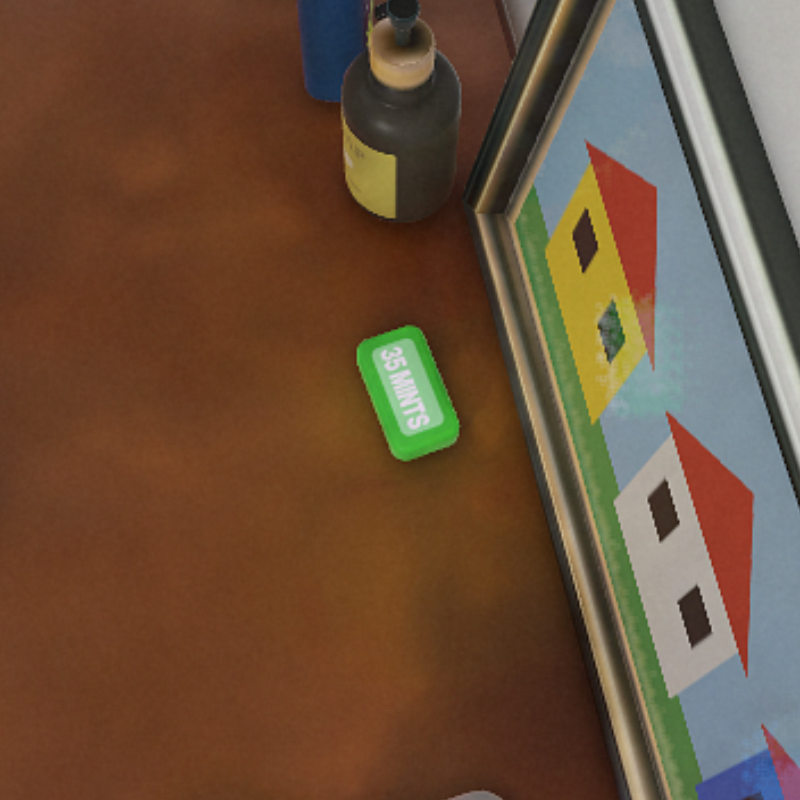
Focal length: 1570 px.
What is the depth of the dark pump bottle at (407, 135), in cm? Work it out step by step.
Real size ≈ 7.2 cm
Endpoints: (343, 135), (458, 135)
Apparent size = 458 - 343 = 115 px
Depth = focal length · real size / apparent size = 1570 · 7.2 / 115 = 98.3 cm
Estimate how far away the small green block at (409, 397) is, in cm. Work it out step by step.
Real size ≈ 8.1 cm
Endpoints: (385, 334), (430, 452)
Apparent size = √((430 - 385)² + (452 - 334)²) = 126 px
Depth = focal length · real size / apparent size = 1570 · 8.1 / 126 = 100.9 cm
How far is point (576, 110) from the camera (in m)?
0.876
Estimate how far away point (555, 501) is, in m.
0.953
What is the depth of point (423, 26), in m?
0.918
